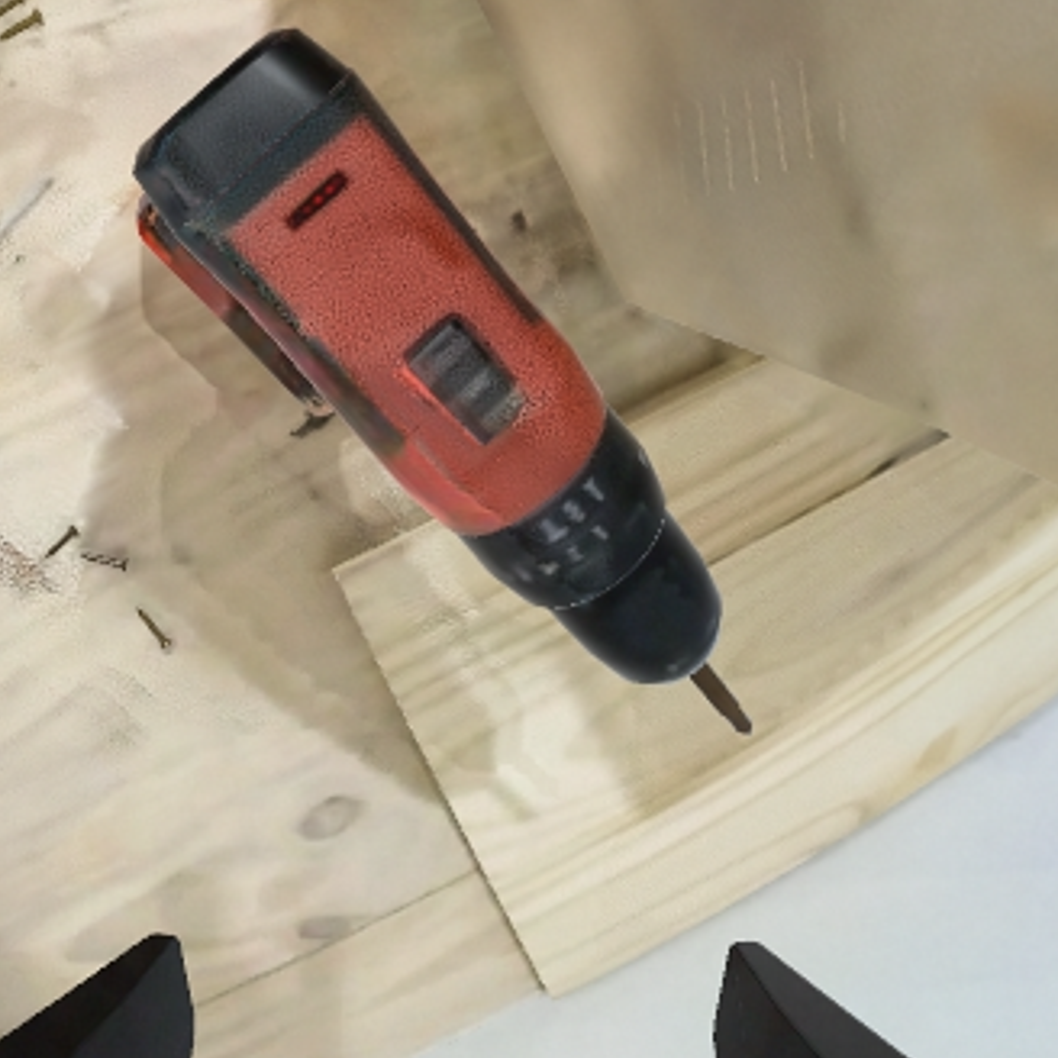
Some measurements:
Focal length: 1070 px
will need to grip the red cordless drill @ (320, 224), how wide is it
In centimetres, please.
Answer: 4.9
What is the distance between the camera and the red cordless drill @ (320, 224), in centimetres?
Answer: 20.4
